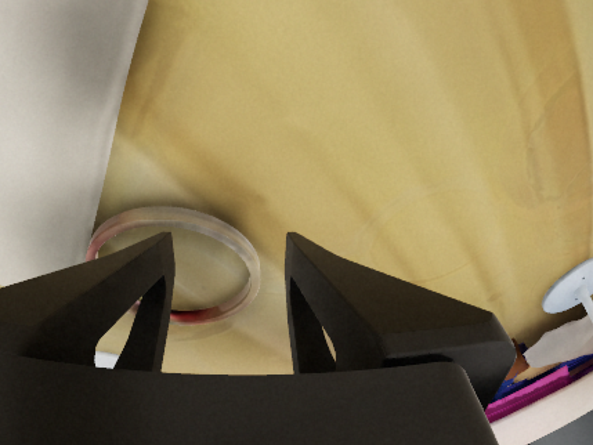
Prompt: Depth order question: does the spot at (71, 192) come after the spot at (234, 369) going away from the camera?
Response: No

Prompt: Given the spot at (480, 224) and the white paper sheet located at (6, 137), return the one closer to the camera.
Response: The white paper sheet located at (6, 137)

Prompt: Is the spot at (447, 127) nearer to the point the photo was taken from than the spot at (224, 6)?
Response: No

